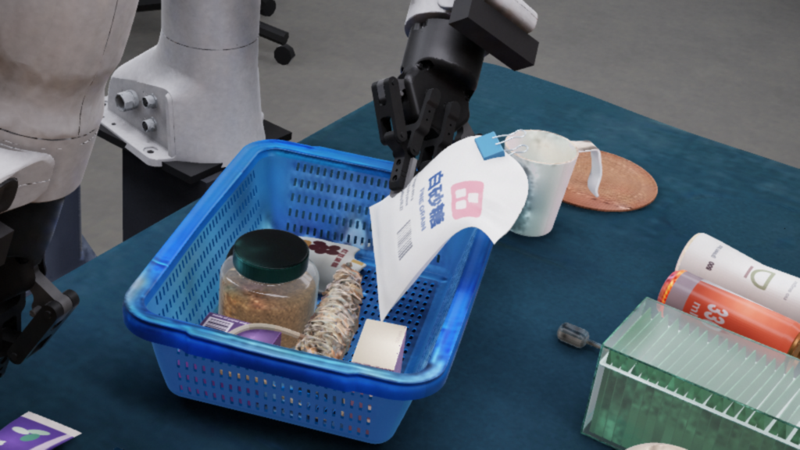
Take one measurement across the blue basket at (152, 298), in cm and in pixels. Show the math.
Actual span ≈ 27.6 cm
Edges: (161, 248), (467, 323)
Apparent span = √((467 − 161)² + (323 − 248)²) = 315 px
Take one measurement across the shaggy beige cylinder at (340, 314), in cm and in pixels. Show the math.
Actual span ≈ 4.1 cm
Edges: (318, 303), (358, 323)
Apparent span = √((358 − 318)² + (323 − 303)²) = 45 px
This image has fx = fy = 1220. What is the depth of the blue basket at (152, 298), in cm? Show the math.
Distance = focal length × actual span ÷ apparent span = 1220 × 27.6 ÷ 315 = 106.9 cm
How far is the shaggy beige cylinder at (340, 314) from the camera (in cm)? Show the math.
Distance = focal length × actual span ÷ apparent span = 1220 × 4.1 ÷ 45 = 111.2 cm
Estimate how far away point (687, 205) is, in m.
1.464
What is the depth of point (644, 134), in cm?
162.1
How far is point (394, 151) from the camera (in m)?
1.116
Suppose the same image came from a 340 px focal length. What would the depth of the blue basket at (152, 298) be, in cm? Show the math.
Distance = focal length × actual span ÷ apparent span = 340 × 27.6 ÷ 315 = 29.8 cm
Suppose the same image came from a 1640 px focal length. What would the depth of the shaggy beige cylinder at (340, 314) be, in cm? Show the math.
Distance = focal length × actual span ÷ apparent span = 1640 × 4.1 ÷ 45 = 149.4 cm
